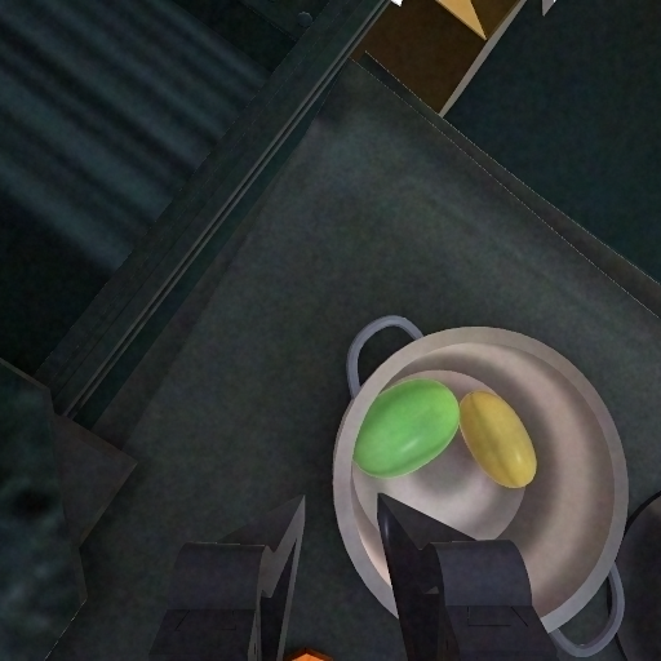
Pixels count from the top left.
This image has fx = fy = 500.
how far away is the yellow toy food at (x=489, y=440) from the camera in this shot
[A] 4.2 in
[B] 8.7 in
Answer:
[B]
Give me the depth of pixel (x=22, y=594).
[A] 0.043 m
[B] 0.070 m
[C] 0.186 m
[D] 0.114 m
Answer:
[C]
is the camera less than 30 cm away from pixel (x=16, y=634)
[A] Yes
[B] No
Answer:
[A]
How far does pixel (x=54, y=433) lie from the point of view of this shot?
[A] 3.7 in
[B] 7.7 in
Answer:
[B]
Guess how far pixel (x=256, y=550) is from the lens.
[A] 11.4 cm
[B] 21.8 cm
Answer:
[A]
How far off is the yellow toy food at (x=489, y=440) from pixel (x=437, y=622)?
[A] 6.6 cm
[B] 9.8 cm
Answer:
[B]
